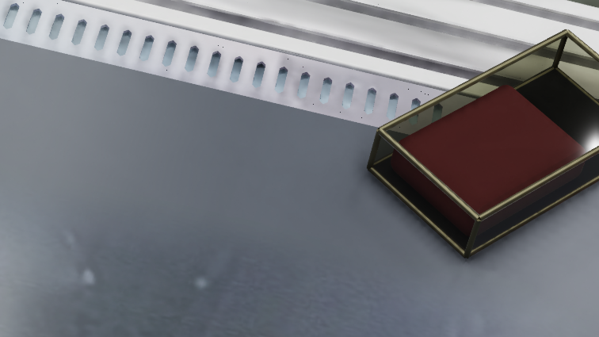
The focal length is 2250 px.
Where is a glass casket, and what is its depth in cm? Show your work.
Pixel: (551, 140)
Edge pixels: (477, 74), (556, 206)
Apparent size = √((556 − 477)² + (206 − 74)²) = 154 px
Real size ≈ 7.4 cm
Depth = focal length × real size / apparent size = 2250 × 7.4 / 154 = 108.1 cm
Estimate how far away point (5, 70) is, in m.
1.046
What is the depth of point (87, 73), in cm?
105.6
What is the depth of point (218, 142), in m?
1.043
